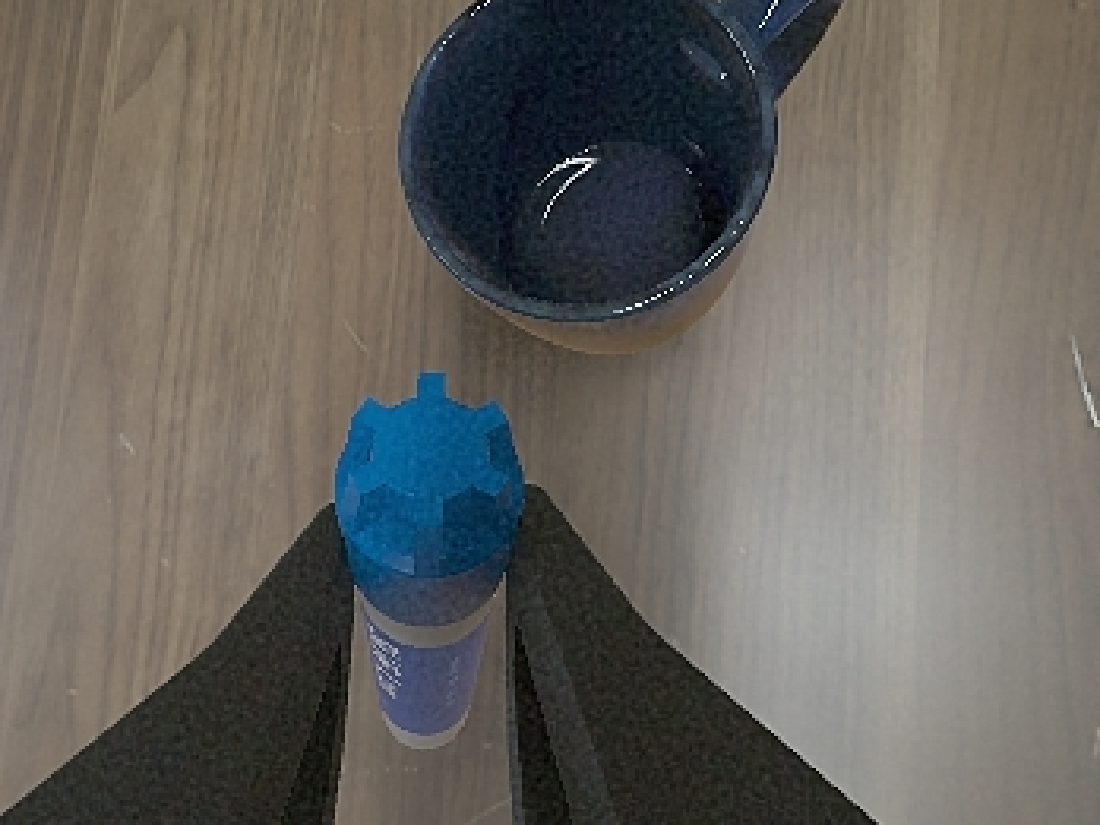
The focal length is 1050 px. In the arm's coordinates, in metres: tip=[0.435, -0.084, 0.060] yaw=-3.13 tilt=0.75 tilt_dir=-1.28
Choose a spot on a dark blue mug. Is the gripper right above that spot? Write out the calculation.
Dark blue mug: pixel (573, 134)
Where the gripper would land: (465, 532)
Gap right in the picture ≈ -0.008 m (measured parallel to the ground, though from here the point appears right of the landing spot)
Gap up in the picture ≈ 0.117 m
Picture right, in the arm's axes = (cos(yaw), sin(yaw)) = (cos(-3.13), sin(-3.13)) = (-1.000, -0.012)
Picture up, in the arm's axes = (-sin(yaw), cos(yaw)) = (0.012, -1.000)
Move = gap right × picture right + gap up × picture up = -0.008 × (-1.000, -0.012) + 0.117 × (0.012, -1.000) = (0.009, -0.117) m
New position = tip + move = (0.435, -0.084) + (0.009, -0.117) = (0.444, -0.201) m
Distance to move = √(0.009² + (-0.117)²) = 0.117 m
Lined up (within 0.02 m)? 0.117 ≥ 0.02, so no
